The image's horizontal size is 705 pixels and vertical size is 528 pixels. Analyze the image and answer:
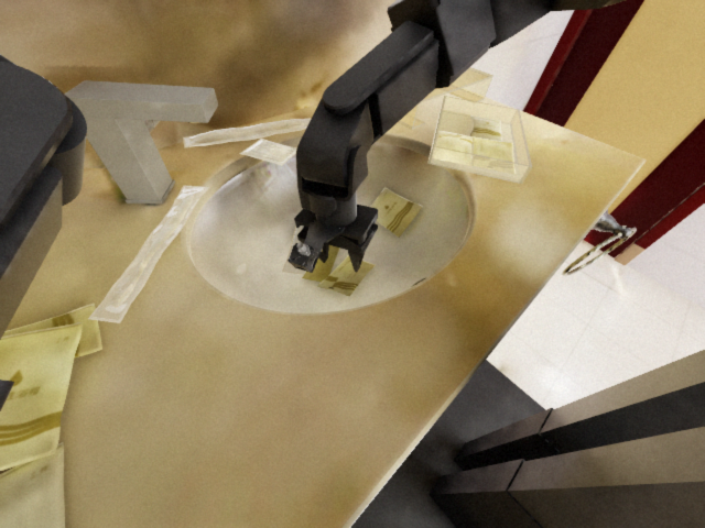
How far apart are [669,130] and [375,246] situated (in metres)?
1.430

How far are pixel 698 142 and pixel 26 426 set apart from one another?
73.65 inches

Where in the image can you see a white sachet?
(282, 153)

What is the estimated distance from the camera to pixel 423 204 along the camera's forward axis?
555mm

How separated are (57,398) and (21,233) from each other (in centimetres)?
15.4

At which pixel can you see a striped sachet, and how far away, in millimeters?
[397, 219], 562 millimeters

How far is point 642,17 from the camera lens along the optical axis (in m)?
1.062

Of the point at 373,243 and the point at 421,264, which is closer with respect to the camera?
the point at 421,264

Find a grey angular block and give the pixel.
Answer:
[105,102]

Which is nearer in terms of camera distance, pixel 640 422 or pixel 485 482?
pixel 640 422

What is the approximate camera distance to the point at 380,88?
0.319 m

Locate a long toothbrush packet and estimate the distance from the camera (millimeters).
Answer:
[268, 128], 484 millimeters

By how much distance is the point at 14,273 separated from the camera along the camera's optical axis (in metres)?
0.139

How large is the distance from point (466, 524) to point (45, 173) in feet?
2.486

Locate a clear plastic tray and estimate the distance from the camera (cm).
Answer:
(449, 112), 60.9 cm

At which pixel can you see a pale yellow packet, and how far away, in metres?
[89, 344], 0.242 metres

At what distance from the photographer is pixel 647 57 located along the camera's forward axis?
1.096m

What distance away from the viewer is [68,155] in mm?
164

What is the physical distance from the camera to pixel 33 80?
153 mm

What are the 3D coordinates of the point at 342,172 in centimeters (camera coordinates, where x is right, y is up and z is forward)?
(-1.1, 10.0, 30.9)

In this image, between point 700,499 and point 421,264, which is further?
point 421,264

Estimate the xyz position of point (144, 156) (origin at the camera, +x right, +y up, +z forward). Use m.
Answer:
(-0.243, 0.126, 0.334)

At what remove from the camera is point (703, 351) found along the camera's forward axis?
25.2 centimetres
